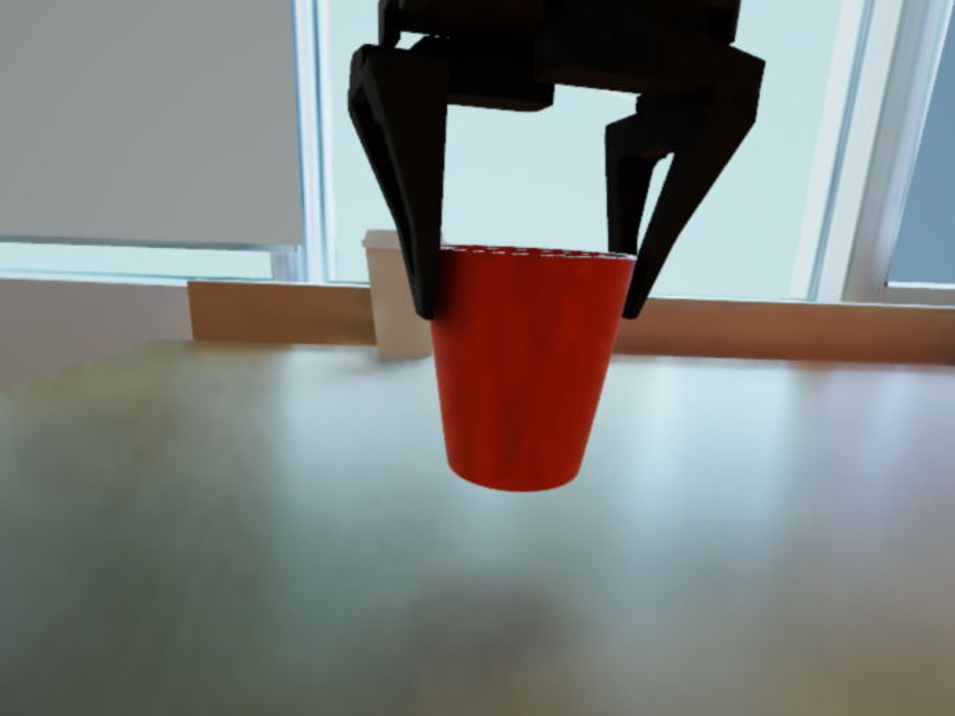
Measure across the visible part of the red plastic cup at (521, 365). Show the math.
Real size ≈ 8.7 cm
Edges: (504, 491), (539, 247)
Apparent size = √((539 − 504)² + (491 − 247)²) = 246 px
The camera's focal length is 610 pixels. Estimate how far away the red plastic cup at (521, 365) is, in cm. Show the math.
Distance = focal length × real size ÷ apparent size = 610 × 8.7 ÷ 246 = 21.6 cm
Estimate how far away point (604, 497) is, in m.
0.322
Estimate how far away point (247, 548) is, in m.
0.258
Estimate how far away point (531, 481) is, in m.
0.223
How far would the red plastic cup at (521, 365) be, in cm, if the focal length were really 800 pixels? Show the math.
Distance = focal length × real size ÷ apparent size = 800 × 8.7 ÷ 246 = 28.3 cm
